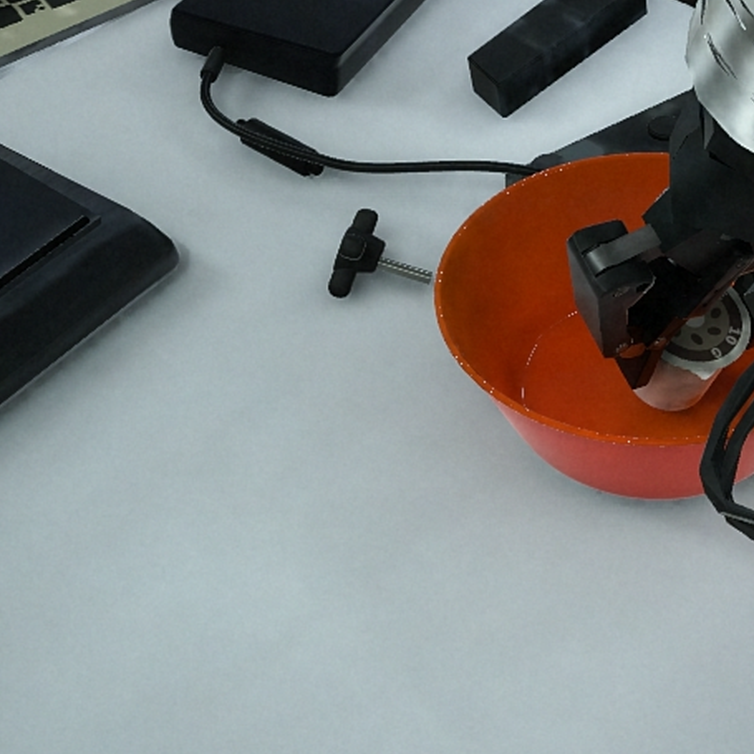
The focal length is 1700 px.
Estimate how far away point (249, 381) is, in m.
0.753
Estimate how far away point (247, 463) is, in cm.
71.4
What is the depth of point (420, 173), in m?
0.868
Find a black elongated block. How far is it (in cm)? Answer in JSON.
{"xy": [494, 70], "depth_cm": 89.8}
